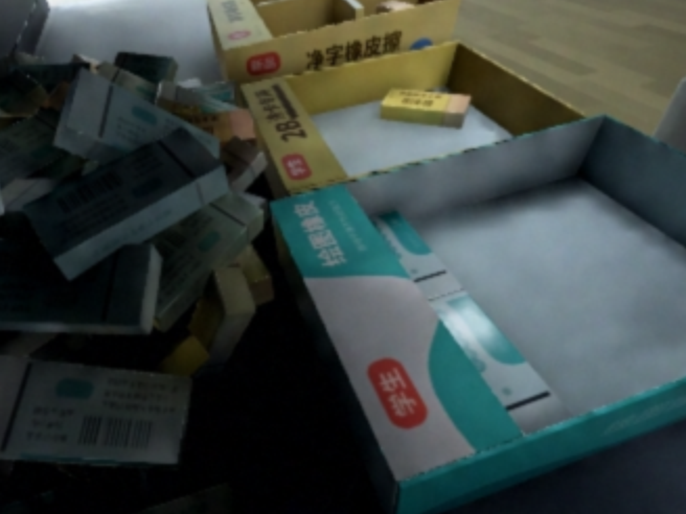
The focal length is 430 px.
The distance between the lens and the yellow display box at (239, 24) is 11.6 inches.
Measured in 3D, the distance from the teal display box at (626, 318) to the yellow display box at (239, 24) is 11.1 inches.
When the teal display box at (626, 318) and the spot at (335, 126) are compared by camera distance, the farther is the spot at (335, 126).
